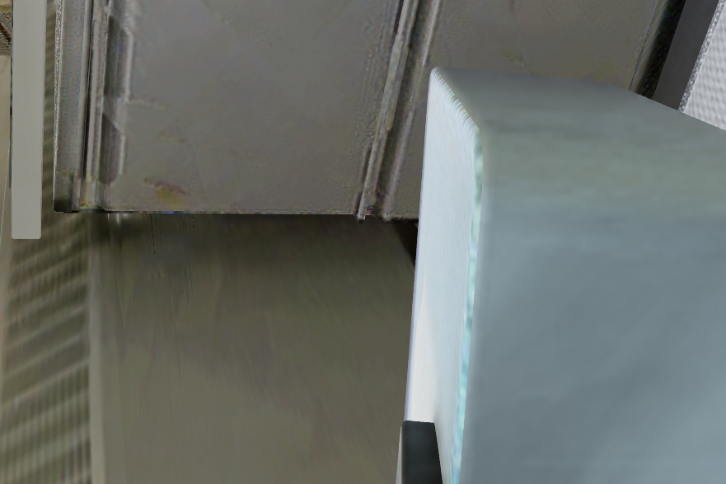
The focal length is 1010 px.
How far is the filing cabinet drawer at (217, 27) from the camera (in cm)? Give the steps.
Real size ≈ 30.9 cm
Endpoints: (83, 20), (393, 38)
Size in the image = √((393 - 83)² + (38 - 20)²) = 311 px
Distance from the camera = focal length · real size / size in the image = 1010 · 30.9 / 311 = 100.4 cm
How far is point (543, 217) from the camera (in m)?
0.12
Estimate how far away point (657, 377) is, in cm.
12.1
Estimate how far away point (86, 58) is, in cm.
97.3
